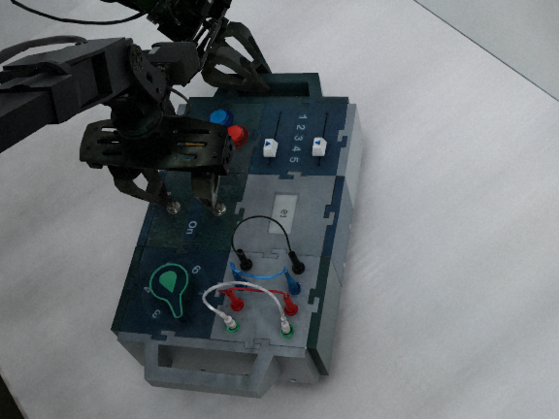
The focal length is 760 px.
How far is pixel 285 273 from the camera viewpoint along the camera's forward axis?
29.28 inches

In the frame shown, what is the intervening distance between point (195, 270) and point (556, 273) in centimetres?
38.5

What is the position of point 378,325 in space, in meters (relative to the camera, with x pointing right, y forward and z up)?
(0.108, 0.827, -0.126)

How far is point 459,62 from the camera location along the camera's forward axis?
3.258 ft

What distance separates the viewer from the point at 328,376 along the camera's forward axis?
0.81 metres

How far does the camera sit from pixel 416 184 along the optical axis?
910 mm

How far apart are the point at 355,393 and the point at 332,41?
19.83 inches

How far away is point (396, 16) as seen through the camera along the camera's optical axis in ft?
3.48

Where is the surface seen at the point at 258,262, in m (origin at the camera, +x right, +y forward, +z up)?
(-0.022, 0.799, -0.055)

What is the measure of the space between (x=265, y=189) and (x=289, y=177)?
0.098 ft

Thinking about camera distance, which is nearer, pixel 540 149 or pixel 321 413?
pixel 321 413

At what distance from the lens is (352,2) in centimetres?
109.3

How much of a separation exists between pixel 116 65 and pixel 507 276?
1.544 feet

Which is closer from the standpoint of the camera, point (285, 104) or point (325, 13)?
point (285, 104)

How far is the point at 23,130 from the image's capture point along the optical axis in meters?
0.48

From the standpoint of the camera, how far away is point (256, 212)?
833 millimetres

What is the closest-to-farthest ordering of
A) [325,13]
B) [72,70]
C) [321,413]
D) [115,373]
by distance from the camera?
[72,70] < [321,413] < [115,373] < [325,13]
